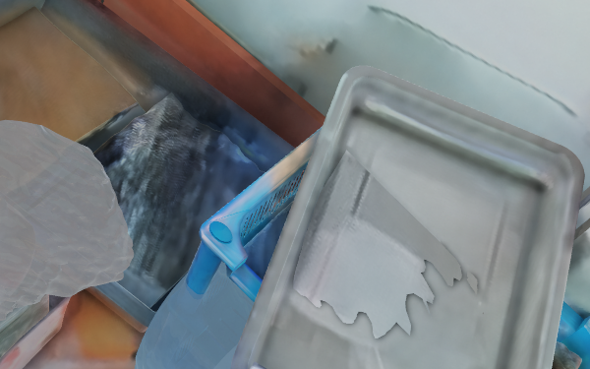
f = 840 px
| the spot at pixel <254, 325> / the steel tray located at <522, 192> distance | 278 millimeters. |
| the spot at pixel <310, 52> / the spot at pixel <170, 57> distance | 180 millimeters. |
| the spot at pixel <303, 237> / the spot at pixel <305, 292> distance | 43 millimeters. |
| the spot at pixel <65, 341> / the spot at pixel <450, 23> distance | 502 millimeters. |
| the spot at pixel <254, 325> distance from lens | 563 millimeters. |
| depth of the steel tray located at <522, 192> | 710 millimeters. |
